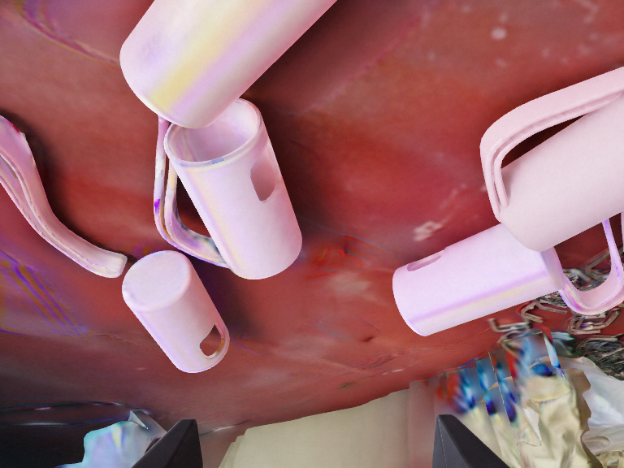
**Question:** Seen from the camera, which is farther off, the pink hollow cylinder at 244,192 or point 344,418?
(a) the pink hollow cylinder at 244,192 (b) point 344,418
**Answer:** (b) point 344,418

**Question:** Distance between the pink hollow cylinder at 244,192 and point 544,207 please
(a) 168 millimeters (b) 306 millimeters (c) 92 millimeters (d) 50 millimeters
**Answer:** (c) 92 millimeters

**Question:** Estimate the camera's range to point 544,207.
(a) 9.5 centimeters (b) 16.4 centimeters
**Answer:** (b) 16.4 centimeters

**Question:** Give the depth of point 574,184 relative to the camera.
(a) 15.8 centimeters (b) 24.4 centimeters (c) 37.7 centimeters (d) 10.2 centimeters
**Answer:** (a) 15.8 centimeters

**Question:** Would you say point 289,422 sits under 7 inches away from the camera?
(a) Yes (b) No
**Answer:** (b) No

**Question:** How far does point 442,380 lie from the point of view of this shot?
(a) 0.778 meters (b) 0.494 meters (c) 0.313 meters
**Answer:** (c) 0.313 meters

